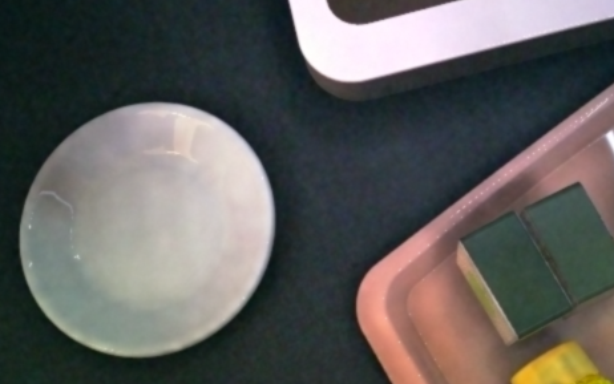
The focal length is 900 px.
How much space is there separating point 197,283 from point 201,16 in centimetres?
11.3

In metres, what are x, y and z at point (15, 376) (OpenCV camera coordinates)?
(-0.112, 0.071, 0.346)

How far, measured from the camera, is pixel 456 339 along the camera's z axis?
0.322 meters

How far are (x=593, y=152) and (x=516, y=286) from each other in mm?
76

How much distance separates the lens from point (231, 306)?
329mm

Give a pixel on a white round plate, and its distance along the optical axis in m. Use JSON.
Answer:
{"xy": [150, 219], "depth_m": 0.351}

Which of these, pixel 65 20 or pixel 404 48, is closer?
pixel 404 48

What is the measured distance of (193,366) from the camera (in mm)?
337

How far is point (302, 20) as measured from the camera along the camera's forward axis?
0.330 meters

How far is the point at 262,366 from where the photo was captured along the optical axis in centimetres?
33.3

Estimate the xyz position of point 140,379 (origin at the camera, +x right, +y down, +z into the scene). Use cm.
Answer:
(-6.3, 7.1, 33.8)

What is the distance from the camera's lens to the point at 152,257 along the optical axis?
347 millimetres

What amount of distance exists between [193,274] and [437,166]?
10.2 centimetres

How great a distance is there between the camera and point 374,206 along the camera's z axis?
0.343 meters

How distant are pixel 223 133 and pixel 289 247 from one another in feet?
0.166

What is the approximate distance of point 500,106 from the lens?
1.137 feet

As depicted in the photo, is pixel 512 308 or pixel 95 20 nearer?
pixel 512 308
